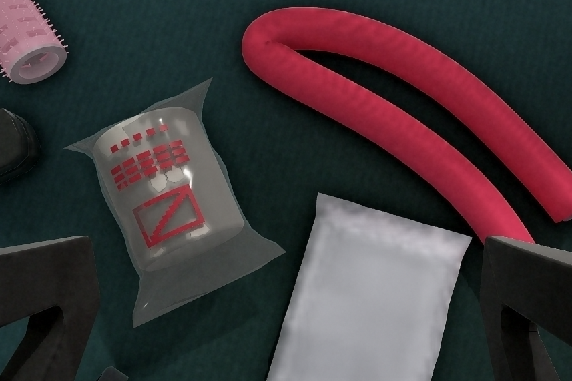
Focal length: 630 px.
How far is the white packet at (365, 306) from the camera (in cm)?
19.8
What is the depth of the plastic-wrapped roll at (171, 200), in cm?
19.4
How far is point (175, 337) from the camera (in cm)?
21.2
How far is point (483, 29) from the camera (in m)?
0.231
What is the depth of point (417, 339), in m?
0.196
